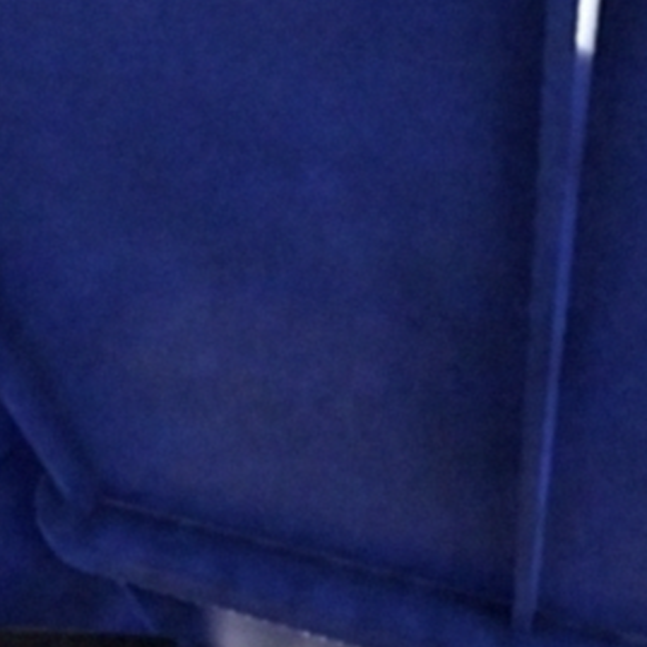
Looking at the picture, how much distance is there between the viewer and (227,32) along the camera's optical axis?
0.088 meters

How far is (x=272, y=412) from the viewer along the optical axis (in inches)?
5.17

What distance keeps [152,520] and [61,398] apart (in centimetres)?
3.8

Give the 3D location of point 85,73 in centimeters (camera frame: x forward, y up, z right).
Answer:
(10.2, 3.4, -3.1)

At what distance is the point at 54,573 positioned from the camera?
0.239m

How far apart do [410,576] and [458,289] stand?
80 mm

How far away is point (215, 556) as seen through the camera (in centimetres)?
16.3

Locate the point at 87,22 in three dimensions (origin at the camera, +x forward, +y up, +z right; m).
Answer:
(0.097, 0.039, -0.029)

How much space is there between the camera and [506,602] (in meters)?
0.140

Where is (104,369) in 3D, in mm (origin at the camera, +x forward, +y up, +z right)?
(146, -9, -41)

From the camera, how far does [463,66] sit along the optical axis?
76 mm

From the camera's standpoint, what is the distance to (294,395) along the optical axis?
0.412ft

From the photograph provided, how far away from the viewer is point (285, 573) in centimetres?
15.5

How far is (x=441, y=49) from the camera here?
0.077 m
